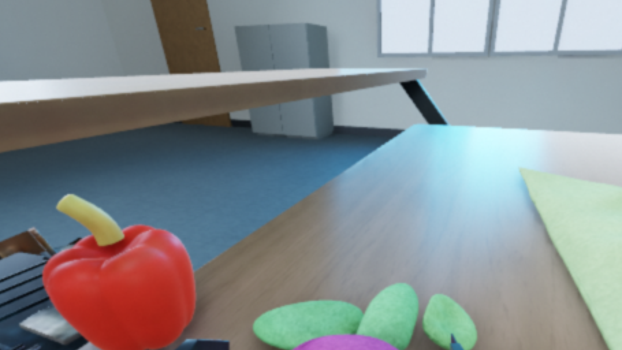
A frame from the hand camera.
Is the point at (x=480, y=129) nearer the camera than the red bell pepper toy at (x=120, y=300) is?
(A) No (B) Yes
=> A
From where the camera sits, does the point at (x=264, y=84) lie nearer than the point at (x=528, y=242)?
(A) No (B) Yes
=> A
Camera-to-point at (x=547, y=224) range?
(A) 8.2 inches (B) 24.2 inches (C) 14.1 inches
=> A
